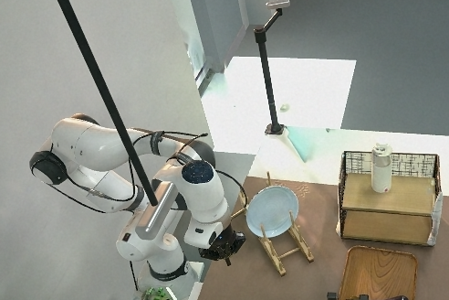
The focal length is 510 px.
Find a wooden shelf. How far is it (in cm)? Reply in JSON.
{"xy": [365, 214], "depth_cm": 174.2}
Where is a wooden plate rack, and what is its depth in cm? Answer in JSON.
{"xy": [268, 247], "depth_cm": 165.5}
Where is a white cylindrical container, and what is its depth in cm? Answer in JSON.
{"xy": [379, 160], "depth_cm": 152.0}
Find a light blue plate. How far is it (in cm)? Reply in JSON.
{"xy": [267, 213], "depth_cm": 165.7}
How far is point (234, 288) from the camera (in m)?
1.60
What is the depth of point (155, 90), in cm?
247.7
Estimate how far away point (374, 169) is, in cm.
156.0
